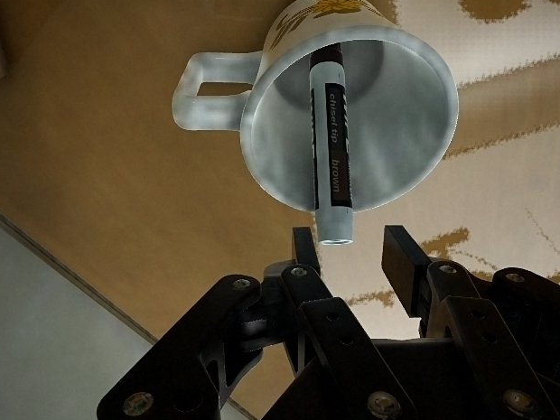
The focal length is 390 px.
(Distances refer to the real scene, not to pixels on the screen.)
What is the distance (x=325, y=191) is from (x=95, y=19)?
0.531 ft

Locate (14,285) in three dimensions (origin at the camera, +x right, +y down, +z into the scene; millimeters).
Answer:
(-222, 64, 329)

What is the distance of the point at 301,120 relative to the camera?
0.24 metres

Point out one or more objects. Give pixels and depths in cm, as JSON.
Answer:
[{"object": "marker", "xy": [331, 199], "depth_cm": 18.7}]

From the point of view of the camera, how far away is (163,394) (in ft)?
0.26

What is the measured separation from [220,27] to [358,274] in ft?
0.87

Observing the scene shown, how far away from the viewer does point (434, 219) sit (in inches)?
13.64

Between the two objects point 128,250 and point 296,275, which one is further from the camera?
point 128,250

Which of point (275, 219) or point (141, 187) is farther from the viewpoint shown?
point (275, 219)

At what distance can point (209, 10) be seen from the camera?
0.22 meters

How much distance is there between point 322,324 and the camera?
0.09 meters

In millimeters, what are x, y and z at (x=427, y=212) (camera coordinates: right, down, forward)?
(127, 2, 341)

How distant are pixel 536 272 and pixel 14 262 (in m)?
0.50

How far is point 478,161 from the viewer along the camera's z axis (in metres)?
0.30

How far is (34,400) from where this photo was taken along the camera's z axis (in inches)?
12.46

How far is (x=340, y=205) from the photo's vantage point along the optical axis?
186mm

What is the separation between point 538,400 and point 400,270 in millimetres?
77

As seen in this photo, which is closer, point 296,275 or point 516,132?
point 296,275
